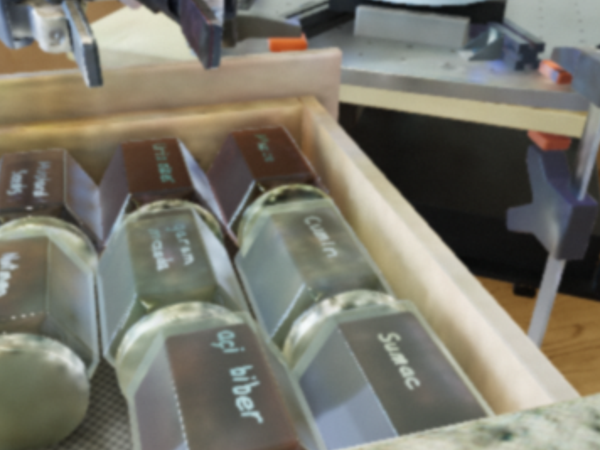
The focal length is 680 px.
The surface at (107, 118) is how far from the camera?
46.1 cm
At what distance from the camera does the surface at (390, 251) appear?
37.6 cm
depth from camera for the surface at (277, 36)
63.1 cm
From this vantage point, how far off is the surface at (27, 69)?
156.8 cm
